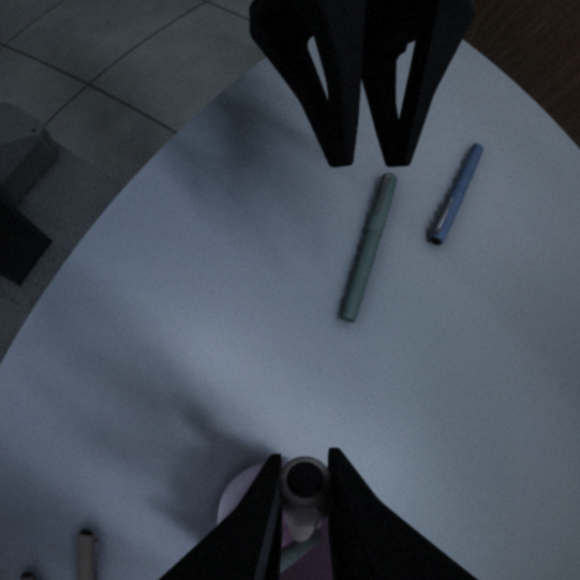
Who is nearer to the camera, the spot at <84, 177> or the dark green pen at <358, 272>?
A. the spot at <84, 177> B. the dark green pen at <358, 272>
B. the dark green pen at <358, 272>
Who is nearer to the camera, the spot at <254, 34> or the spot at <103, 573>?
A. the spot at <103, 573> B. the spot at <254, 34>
B. the spot at <254, 34>
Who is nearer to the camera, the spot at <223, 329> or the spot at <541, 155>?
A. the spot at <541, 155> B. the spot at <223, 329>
B. the spot at <223, 329>
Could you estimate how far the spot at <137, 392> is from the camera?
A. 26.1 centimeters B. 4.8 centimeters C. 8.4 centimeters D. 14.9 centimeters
A. 26.1 centimeters
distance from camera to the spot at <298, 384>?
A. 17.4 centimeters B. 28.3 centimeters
B. 28.3 centimeters
